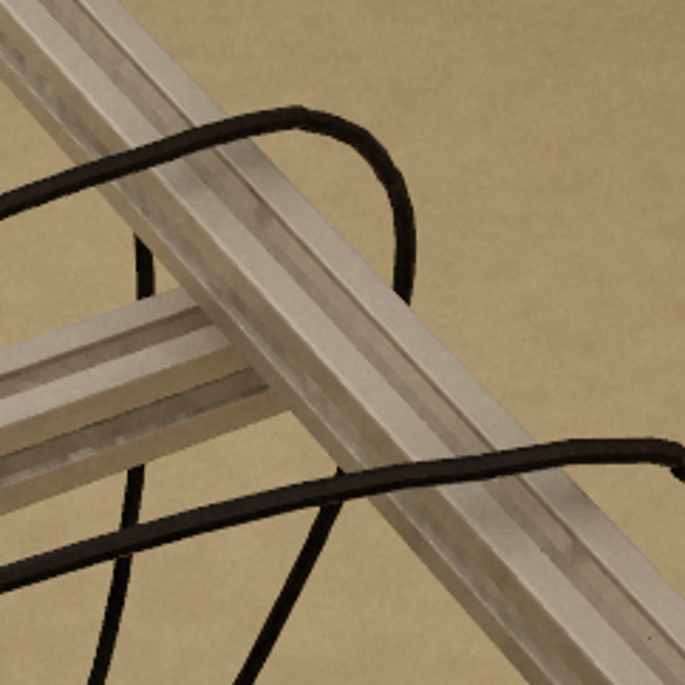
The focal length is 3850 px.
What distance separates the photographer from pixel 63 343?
67.2cm

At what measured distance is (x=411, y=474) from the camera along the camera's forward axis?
1.914 ft

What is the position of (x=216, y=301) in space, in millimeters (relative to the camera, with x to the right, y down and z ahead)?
(-22, -7, 669)

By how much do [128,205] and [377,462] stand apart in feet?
0.278

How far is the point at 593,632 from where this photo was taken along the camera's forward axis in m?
0.580

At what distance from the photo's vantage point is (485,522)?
60.1 cm

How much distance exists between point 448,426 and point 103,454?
7.2 centimetres

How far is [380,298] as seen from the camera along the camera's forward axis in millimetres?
647

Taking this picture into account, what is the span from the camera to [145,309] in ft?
2.227

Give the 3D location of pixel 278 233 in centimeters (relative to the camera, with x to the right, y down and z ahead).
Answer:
(-1.1, -1.9, 67.1)

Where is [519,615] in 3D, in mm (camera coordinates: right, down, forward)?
(28, 43, 605)

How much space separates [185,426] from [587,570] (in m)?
0.103

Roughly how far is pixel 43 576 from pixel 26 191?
9.8cm

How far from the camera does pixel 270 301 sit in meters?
0.647

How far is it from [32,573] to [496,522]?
7.9 cm

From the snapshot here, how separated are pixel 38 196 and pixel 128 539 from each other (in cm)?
9.4

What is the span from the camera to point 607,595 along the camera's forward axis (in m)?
0.595

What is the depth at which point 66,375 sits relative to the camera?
26.52 inches
